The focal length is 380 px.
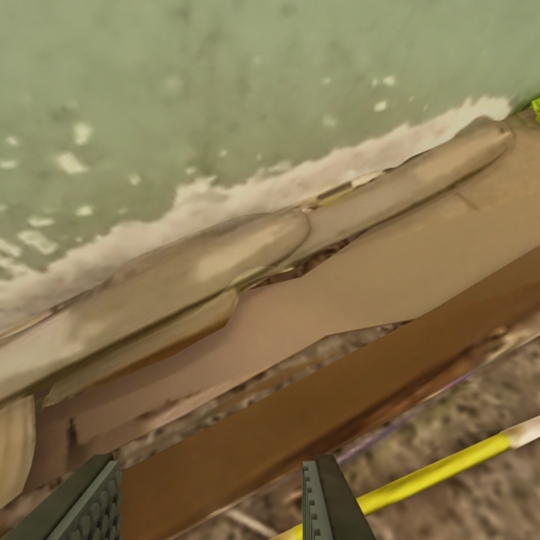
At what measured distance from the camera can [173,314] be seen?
166 millimetres

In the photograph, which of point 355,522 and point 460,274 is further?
point 460,274

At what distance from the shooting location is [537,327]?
0.15 m

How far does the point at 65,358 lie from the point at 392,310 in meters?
0.14

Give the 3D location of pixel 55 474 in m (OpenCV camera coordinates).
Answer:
(-0.086, 0.082, 0.151)

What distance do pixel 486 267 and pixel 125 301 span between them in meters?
0.16

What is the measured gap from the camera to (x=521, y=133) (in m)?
0.22

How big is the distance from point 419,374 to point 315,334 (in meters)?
0.04

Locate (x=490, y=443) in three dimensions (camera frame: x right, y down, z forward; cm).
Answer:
(7.5, 5.9, 12.9)

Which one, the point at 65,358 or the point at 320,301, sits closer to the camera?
the point at 65,358

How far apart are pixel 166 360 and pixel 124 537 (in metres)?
0.07

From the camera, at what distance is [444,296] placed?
167 mm

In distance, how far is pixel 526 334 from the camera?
15.0 cm

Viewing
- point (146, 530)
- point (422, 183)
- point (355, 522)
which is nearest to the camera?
point (355, 522)

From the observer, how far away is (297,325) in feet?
0.56

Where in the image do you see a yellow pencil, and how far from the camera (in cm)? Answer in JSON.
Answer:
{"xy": [448, 465], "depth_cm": 12.7}

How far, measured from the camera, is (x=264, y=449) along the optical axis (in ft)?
0.46

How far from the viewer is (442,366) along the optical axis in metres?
0.15
